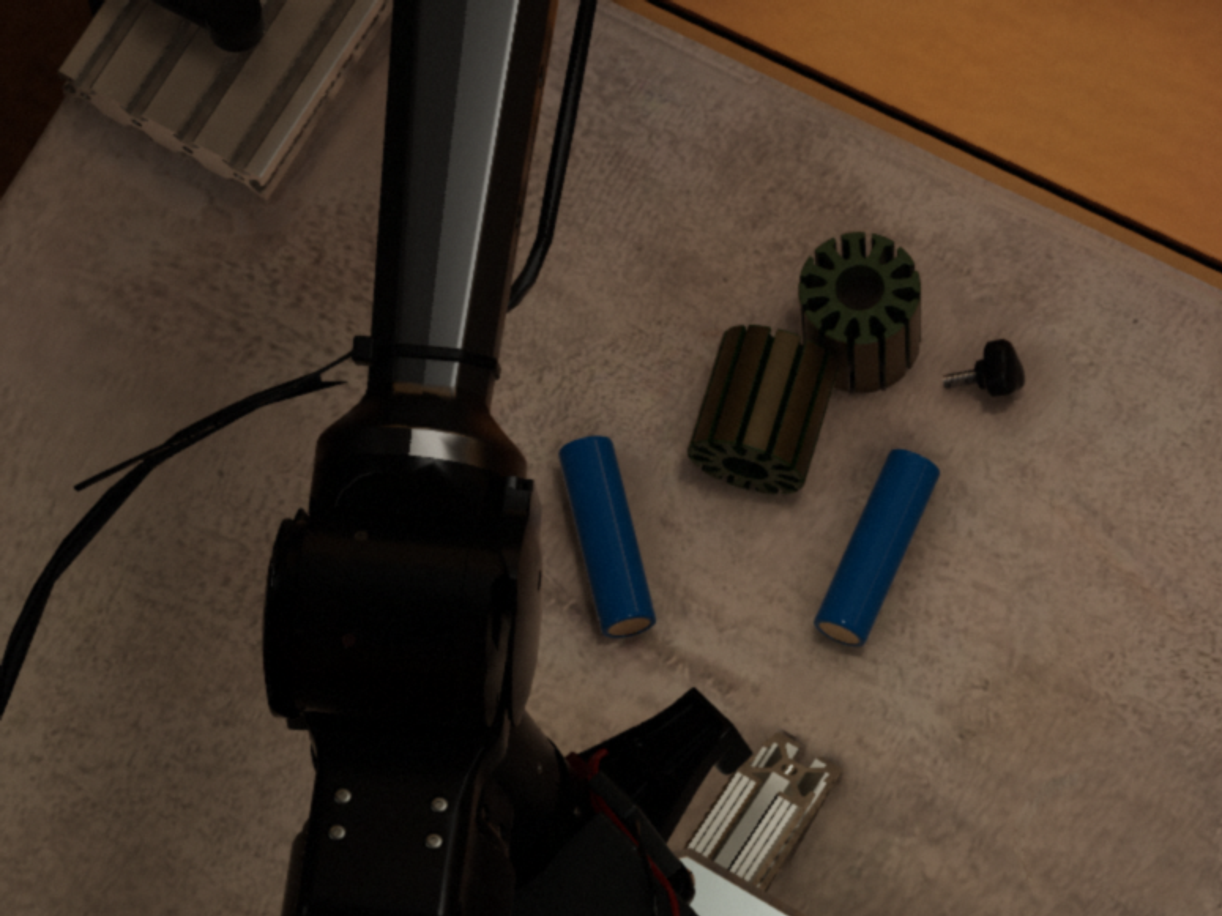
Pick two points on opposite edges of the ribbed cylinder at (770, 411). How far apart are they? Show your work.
Real span ≈ 3.9 cm
Edge pixels: (705, 392), (821, 426)
Span in the image = sqrt((821 - 705)^2 + (426 - 392)^2) = 121 px
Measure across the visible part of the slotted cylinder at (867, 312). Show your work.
Real span ≈ 3.9 cm
Edge pixels: (799, 312), (920, 312)
Span in the image = 920 - 799 = 121 px
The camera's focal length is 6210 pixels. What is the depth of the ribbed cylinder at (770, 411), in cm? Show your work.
Depth = focal length * real span / span in the image = 6210 * 3.9 / 121 = 200.2 cm
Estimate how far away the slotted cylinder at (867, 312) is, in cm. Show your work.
Depth = focal length * real span / span in the image = 6210 * 3.9 / 121 = 200.2 cm
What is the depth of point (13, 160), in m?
2.89
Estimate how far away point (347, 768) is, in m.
1.67
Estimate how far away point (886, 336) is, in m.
2.02
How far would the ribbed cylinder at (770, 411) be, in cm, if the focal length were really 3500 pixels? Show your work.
Depth = focal length * real span / span in the image = 3500 * 3.9 / 121 = 112.8 cm
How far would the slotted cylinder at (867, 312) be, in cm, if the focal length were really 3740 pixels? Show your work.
Depth = focal length * real span / span in the image = 3740 * 3.9 / 121 = 120.5 cm
